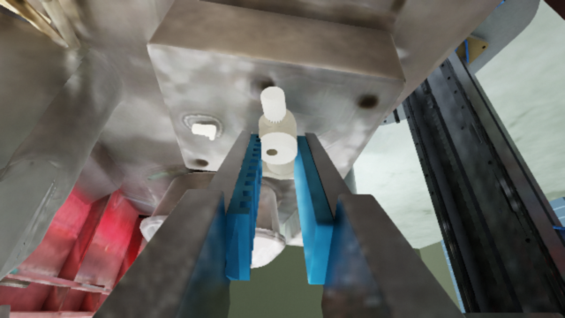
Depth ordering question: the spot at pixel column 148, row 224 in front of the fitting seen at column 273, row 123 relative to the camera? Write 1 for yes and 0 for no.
0
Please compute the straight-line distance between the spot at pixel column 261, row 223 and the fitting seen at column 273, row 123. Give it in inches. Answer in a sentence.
A string stretched from the spot at pixel column 261, row 223 to the fitting seen at column 273, row 123 would measure 6.2 in.
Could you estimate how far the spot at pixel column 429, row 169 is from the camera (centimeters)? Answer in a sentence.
The depth of the spot at pixel column 429, row 169 is 50.7 cm.
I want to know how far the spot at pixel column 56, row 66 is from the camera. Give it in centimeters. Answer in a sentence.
In this image, the depth of the spot at pixel column 56, row 66 is roughly 11.9 cm.
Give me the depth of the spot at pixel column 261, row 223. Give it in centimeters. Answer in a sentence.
The camera is separated from the spot at pixel column 261, row 223 by 22.1 cm.
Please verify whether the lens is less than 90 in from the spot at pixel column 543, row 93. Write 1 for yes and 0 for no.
1
